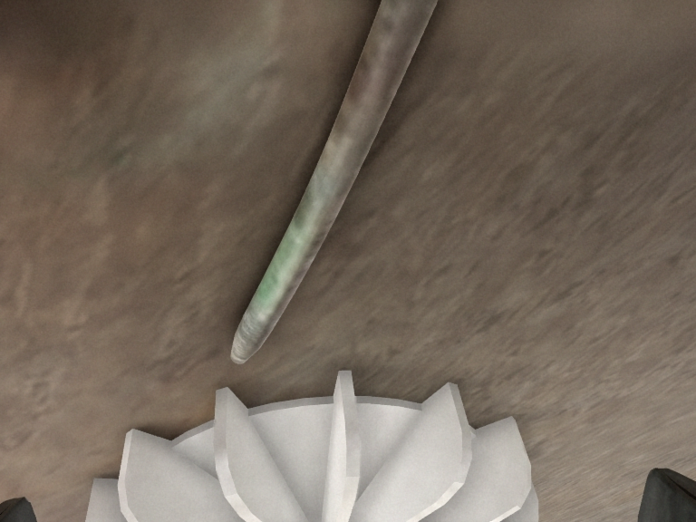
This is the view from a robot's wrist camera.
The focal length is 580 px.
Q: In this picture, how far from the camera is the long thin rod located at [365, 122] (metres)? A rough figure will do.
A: ~0.07 metres.
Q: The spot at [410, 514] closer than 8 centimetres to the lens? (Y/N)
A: N.
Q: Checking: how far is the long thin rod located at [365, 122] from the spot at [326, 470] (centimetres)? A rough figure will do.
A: ~8 centimetres.
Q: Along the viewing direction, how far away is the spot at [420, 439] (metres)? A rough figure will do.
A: ~0.12 metres.
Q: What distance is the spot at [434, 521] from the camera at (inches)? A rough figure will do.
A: ~5 inches.
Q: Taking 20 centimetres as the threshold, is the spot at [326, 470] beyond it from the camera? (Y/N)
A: N.
